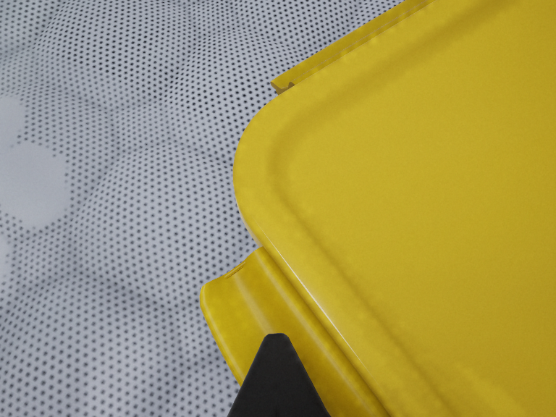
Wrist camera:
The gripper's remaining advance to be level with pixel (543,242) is 36 millimetres.
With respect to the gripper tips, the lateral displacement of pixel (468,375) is 50 millimetres to the right.
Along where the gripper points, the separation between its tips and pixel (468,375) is 9 millimetres.
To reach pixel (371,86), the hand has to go right.
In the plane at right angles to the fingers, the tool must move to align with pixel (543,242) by 77 millimetres to the right and 5 millimetres up.
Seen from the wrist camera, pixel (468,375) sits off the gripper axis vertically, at 17 millimetres down.
